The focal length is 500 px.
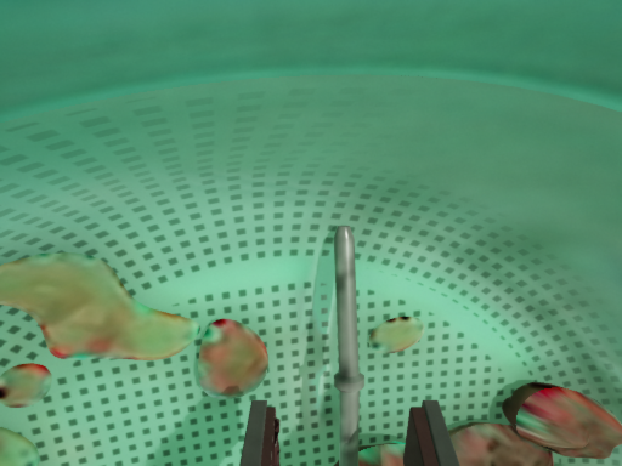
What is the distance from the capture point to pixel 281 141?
0.268 feet

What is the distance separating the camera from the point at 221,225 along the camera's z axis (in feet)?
0.39

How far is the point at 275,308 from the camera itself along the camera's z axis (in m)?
0.13

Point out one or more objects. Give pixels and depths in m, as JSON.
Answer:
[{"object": "metal beater", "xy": [343, 382], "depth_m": 0.122}, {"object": "food scrap", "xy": [563, 428], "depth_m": 0.136}]

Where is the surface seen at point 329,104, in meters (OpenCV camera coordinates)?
(0.002, -0.017, 0.065)

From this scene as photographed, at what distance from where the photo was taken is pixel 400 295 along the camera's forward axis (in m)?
0.14

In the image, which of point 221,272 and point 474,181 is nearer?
point 474,181

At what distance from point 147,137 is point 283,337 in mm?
84

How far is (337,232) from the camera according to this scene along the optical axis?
0.396ft

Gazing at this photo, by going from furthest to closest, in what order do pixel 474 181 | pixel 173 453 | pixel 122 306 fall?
pixel 173 453 → pixel 122 306 → pixel 474 181

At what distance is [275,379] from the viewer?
14.4 cm

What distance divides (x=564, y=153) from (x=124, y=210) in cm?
8.2

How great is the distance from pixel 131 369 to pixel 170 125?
8.8 centimetres

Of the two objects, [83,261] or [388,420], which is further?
[388,420]

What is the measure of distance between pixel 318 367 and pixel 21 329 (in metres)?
0.08

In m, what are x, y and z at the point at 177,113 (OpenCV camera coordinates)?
(-0.016, -0.015, 0.060)

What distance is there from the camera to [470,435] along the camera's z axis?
0.15 m

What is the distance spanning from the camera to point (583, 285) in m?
0.13
